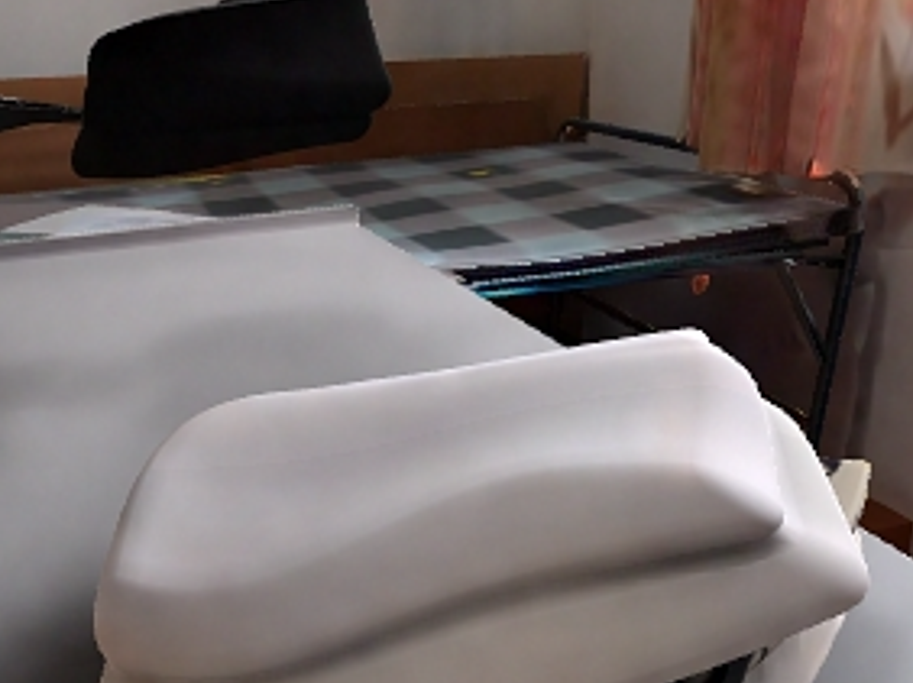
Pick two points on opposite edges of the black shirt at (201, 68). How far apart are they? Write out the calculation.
Real span ~ 14.1 cm
Endpoints: (84, 91), (374, 35)
Apparent span = sqrt((374 - 84)**2 + (91 - 35)**2) = 295 px
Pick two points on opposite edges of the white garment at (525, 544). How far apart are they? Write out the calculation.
Real span ~ 16.3 cm
Endpoints: (93, 612), (834, 497)
Apparent span = sqrt((834 - 93)**2 + (612 - 497)**2) = 750 px
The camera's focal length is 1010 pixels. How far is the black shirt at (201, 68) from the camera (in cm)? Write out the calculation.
Depth = focal length * real span / apparent span = 1010 * 14.1 / 295 = 48.3 cm
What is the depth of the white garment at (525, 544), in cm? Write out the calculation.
Depth = focal length * real span / apparent span = 1010 * 16.3 / 750 = 22.0 cm
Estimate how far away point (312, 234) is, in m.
0.952
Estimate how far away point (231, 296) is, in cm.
76.1
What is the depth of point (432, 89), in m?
2.055
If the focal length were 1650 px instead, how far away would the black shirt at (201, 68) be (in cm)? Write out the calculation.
Depth = focal length * real span / apparent span = 1650 * 14.1 / 295 = 78.9 cm
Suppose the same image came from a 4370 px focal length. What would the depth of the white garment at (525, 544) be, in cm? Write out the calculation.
Depth = focal length * real span / apparent span = 4370 * 16.3 / 750 = 95.0 cm
